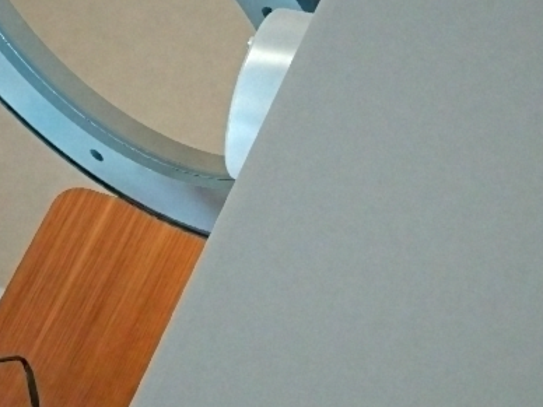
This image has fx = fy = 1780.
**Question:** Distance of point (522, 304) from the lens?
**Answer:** 29.7 cm.

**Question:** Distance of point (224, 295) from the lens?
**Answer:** 30.0 cm.

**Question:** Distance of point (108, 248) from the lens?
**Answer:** 88.7 cm.

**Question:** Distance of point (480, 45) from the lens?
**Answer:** 32.9 cm.

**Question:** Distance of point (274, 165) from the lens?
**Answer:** 31.5 cm.

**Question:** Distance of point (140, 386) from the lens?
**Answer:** 29.2 cm.

